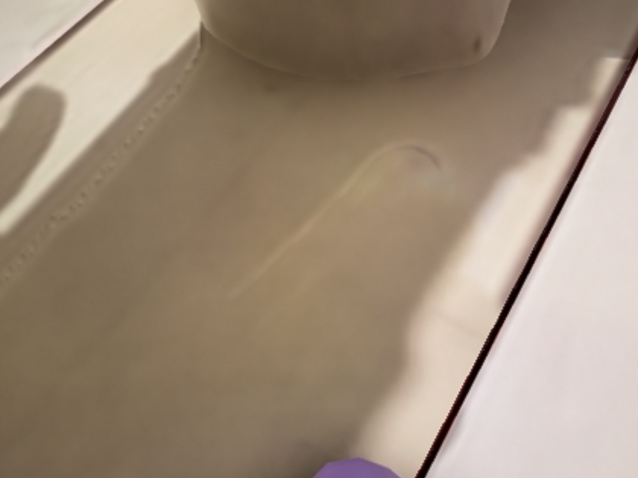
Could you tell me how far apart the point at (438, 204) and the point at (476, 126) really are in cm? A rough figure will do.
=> 3
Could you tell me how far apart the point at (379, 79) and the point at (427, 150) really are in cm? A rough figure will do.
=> 3
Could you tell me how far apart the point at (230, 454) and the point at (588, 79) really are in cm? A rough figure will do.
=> 14
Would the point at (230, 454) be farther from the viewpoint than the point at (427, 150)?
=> No
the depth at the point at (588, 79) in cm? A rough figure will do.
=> 16
